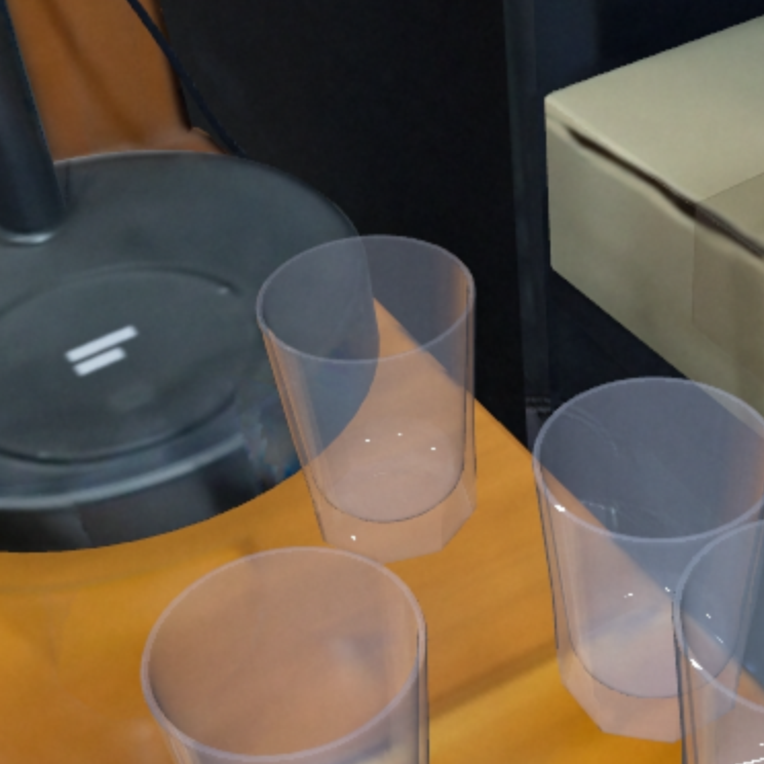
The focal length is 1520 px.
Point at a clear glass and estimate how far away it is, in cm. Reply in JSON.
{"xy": [604, 461], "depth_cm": 34.0}
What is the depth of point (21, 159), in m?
0.442
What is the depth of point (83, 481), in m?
0.376
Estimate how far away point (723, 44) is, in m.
0.472
